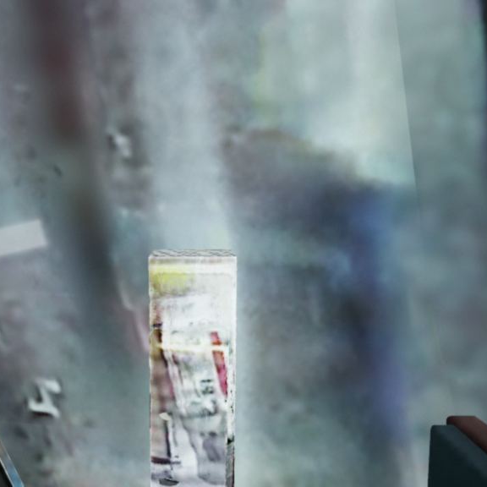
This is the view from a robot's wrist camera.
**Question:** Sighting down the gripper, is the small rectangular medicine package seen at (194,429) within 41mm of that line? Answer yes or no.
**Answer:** no

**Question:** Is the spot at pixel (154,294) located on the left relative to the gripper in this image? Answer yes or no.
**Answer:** yes

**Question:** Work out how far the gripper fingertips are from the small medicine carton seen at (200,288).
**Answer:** about 117mm

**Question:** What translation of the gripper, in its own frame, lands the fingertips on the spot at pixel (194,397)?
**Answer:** right 3mm, then down 45mm, then forward 116mm

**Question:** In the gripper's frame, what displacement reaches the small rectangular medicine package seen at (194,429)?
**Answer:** right 3mm, then down 59mm, then forward 115mm

